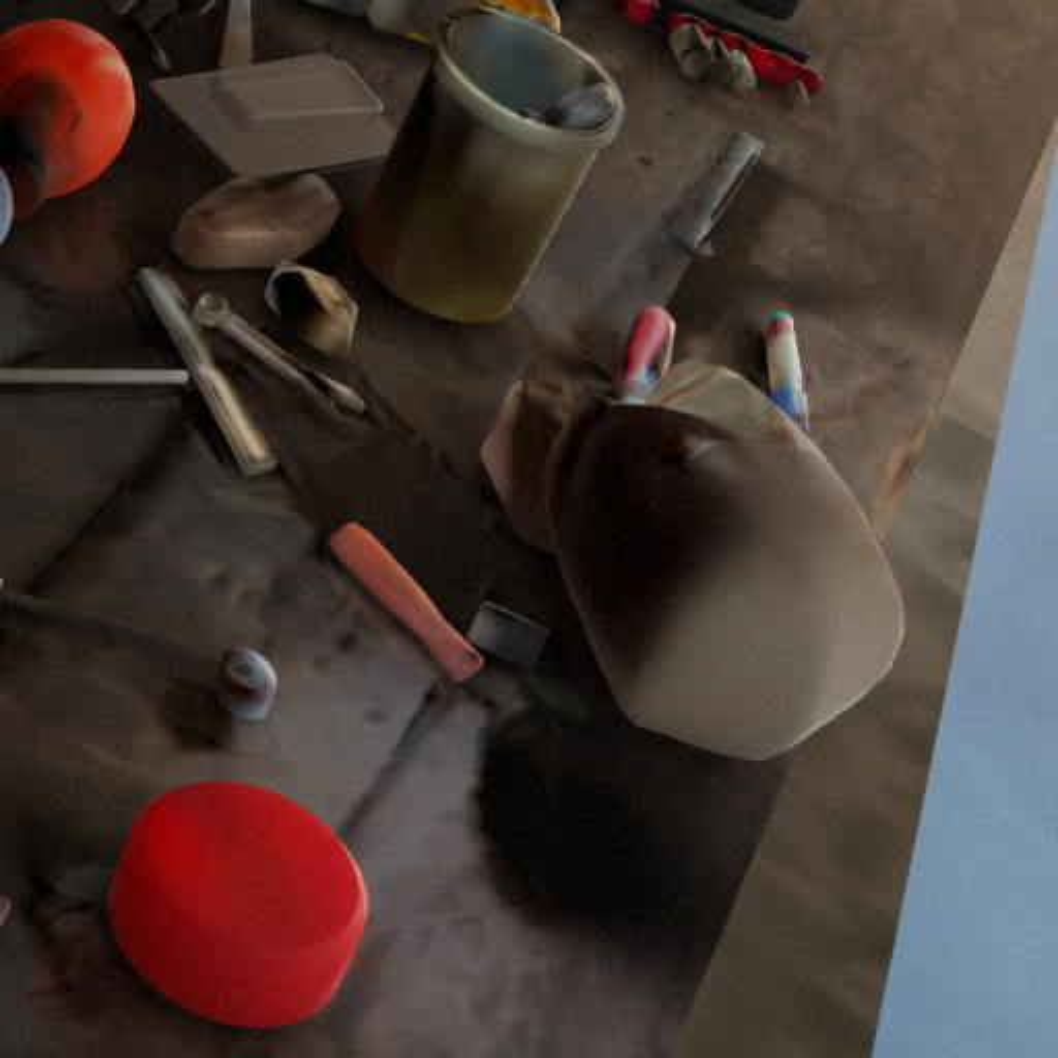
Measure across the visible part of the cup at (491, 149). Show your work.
Real span: about 16.6 cm
Edge pixels: (414, 305), (552, 29)
Span in pixels = sqrt((552 - 414)^2 + (305 - 29)^2) = 309 px
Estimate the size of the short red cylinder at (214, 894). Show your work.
Real span: about 9.7 cm
Edge pixels: (121, 857), (353, 950)
Span in pixels = sqrt((353 - 121)^2 + (950 - 857)^2) = 250 px
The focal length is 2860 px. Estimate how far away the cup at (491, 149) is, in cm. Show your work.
Depth = focal length * real span / span in pixels = 2860 * 16.6 / 309 = 153.6 cm
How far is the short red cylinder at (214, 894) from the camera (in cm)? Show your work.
Depth = focal length * real span / span in pixels = 2860 * 9.7 / 250 = 111.0 cm
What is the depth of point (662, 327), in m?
1.567
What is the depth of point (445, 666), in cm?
131.0
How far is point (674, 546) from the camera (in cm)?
129.2
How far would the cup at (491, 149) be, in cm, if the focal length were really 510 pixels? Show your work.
Depth = focal length * real span / span in pixels = 510 * 16.6 / 309 = 27.4 cm
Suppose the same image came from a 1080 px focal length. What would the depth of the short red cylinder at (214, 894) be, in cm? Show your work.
Depth = focal length * real span / span in pixels = 1080 * 9.7 / 250 = 41.9 cm
